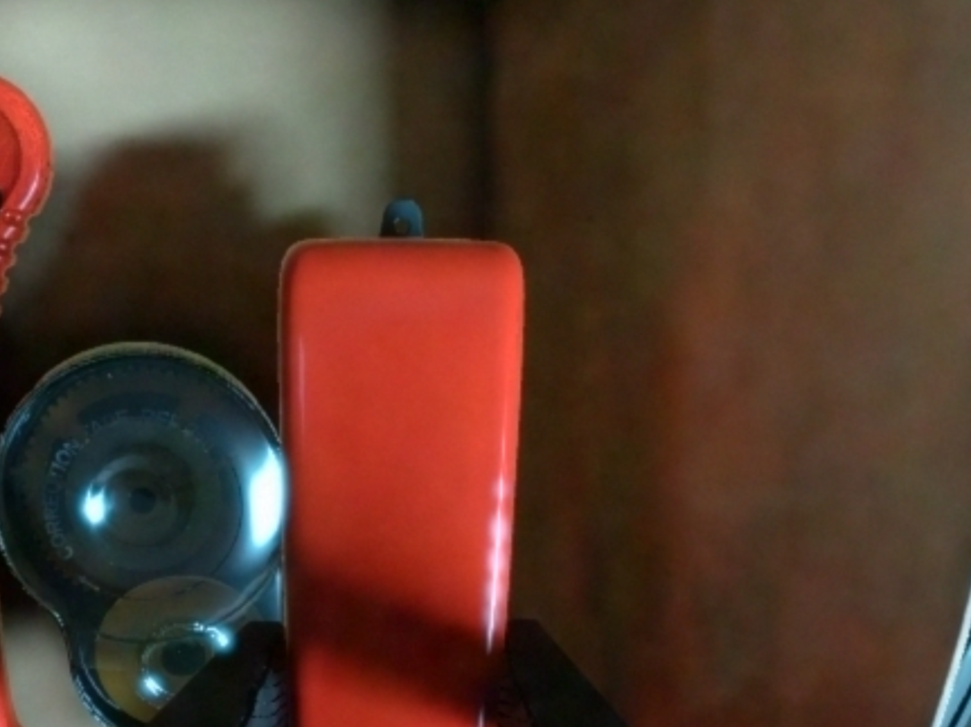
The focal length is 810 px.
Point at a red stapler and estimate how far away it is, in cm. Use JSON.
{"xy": [408, 687], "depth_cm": 7.5}
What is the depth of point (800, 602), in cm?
7.3
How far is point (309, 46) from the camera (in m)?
0.125
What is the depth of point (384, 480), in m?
0.074
